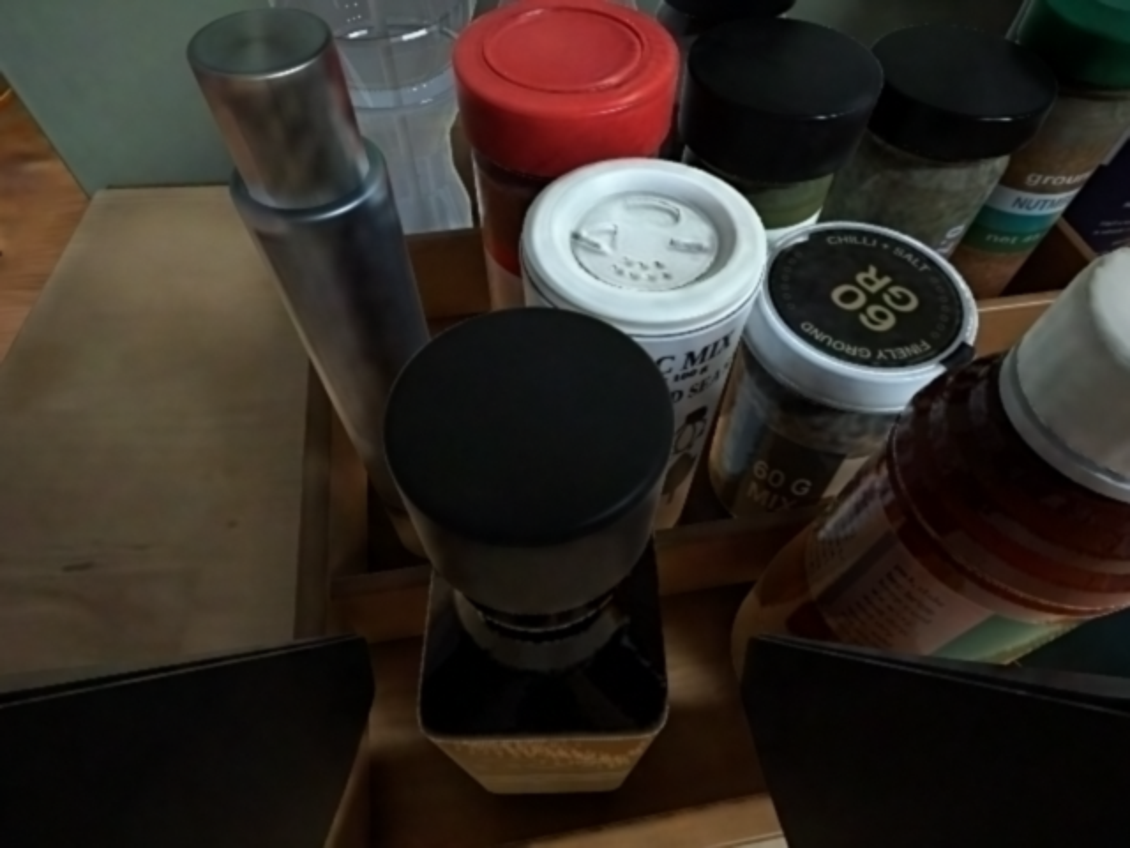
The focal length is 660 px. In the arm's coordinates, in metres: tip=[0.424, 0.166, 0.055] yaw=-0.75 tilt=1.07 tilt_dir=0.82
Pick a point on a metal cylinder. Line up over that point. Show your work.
Metal cylinder: pixel (306, 221)
Going straight down, the gripper lands at: (559, 755)
Error right in the picture ≈ -0.038 m
Error up in the picture ≈ 0.057 m
Picture right, in the arm's axes = (cos(yaw), sin(yaw)) = (cos(-0.75), sin(-0.75)) = (0.732, -0.682)
Picture up, in the arm's axes = (-sin(yaw), cos(yaw)) = (0.682, 0.732)
Move = error right · picture right + error up · picture up = -0.038 · (0.732, -0.682) + 0.057 · (0.682, 0.732) = (0.011, 0.068) m
Goal = tip + move = (0.424, 0.166) + (0.011, 0.068) = (0.435, 0.234) m
Length of the move = √(0.011² + 0.068²) = 0.069 m
Already lined up (within 0.02 m)? 0.069 ≥ 0.02, so no
